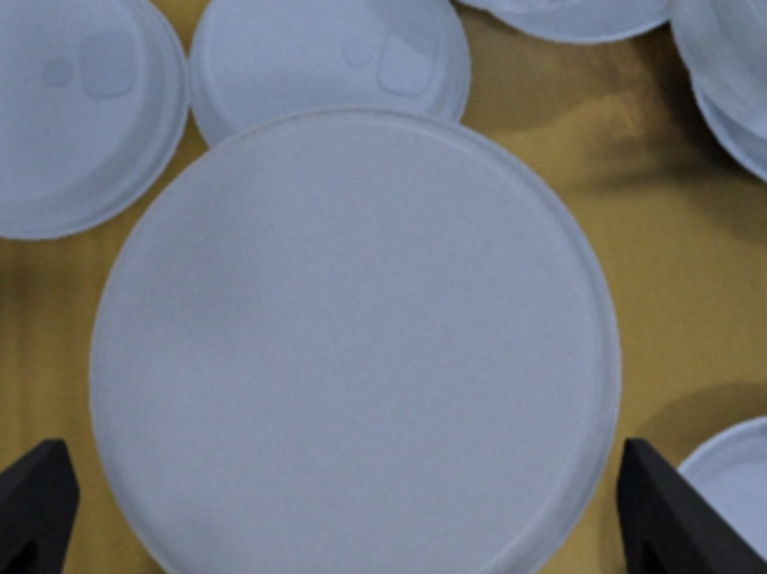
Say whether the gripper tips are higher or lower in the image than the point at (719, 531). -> In the image, the gripper tips appear higher than the point at (719, 531).
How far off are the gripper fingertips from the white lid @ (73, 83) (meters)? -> Estimated at 0.143 m.
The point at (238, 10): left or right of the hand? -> Left, judging by the image.
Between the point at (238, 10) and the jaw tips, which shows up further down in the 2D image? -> The jaw tips are further down in the 2D image.
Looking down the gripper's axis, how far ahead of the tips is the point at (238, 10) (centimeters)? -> 13.1 cm from the fingertips.
